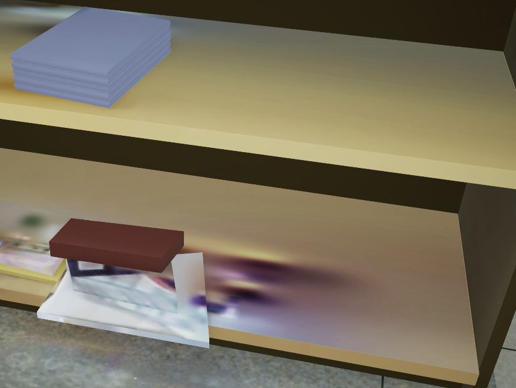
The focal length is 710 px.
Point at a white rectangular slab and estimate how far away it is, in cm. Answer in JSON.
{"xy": [126, 319], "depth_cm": 99.9}
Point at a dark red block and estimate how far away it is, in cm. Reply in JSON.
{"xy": [83, 239], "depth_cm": 106.2}
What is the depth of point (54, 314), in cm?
100.4
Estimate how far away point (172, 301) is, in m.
1.002
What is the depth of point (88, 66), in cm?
87.5
